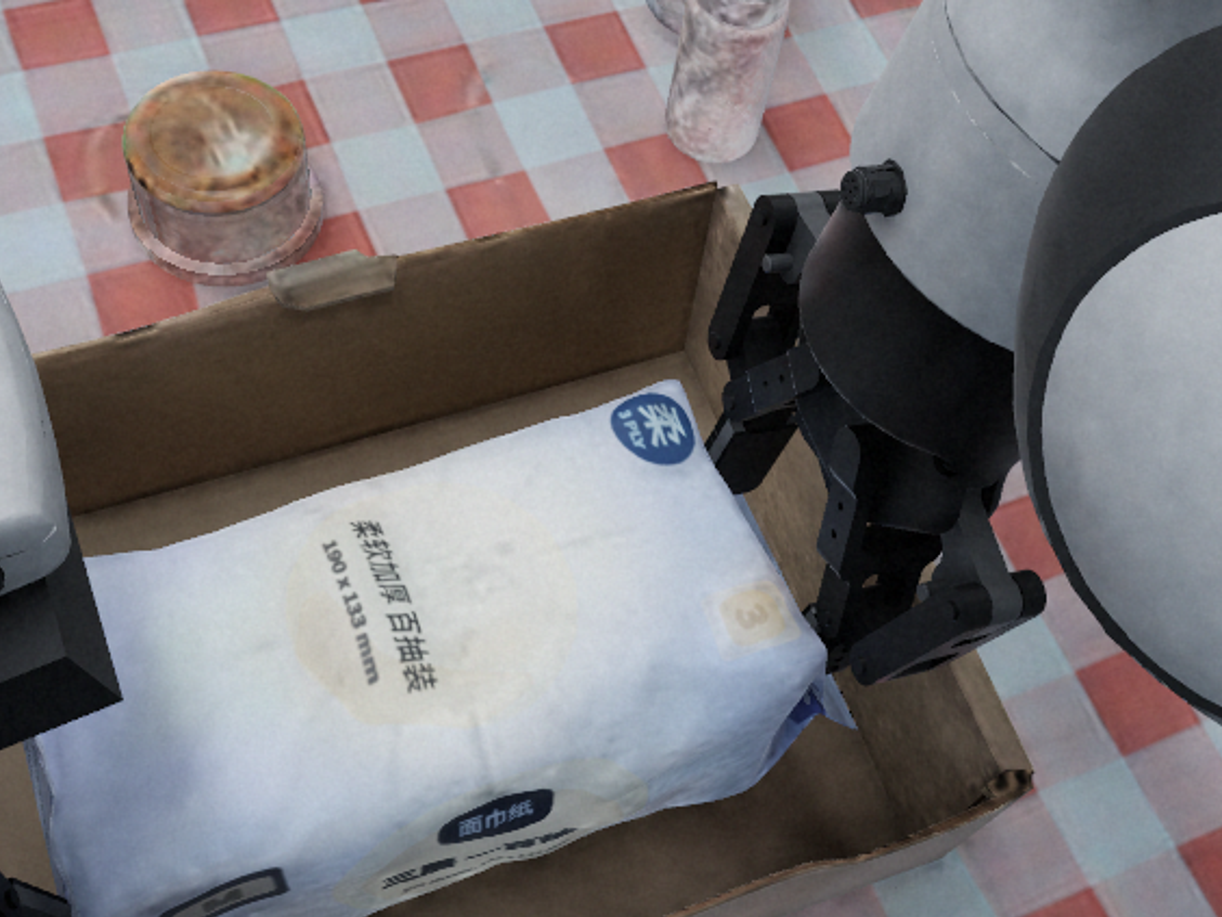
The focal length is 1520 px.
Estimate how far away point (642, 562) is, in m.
0.426
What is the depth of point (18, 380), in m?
0.250
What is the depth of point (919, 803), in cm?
56.6
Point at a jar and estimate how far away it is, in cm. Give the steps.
Pixel: (189, 254)
Edges: (136, 241), (322, 211)
Span in the image = sqrt((322 - 136)^2 + (241 - 211)^2) = 188 px
Physical span ≈ 8.1 cm
Depth = focal length * physical span / span in the image = 1520 * 8.1 / 188 = 65.5 cm
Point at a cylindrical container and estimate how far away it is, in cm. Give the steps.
Pixel: (711, 87)
Edges: (674, 68), (769, 86)
Span in the image = sqrt((769 - 674)^2 + (86 - 68)^2) = 97 px
Physical span ≈ 4.5 cm
Depth = focal length * physical span / span in the image = 1520 * 4.5 / 97 = 70.5 cm
